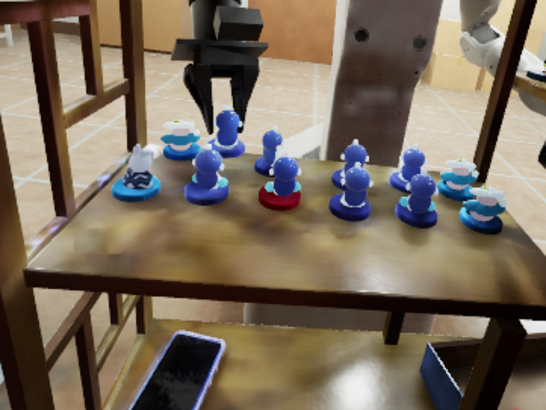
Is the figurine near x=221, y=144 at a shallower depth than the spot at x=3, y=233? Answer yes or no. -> No.
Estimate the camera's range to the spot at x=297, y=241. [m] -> About 0.368m.
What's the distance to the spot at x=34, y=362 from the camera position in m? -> About 0.382m.
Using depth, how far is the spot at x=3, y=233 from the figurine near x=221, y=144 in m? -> About 0.209m.
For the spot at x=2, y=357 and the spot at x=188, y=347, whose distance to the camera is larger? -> The spot at x=188, y=347.
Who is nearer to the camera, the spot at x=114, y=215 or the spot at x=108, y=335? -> The spot at x=114, y=215.
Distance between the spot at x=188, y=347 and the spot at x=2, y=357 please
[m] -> About 0.305m.
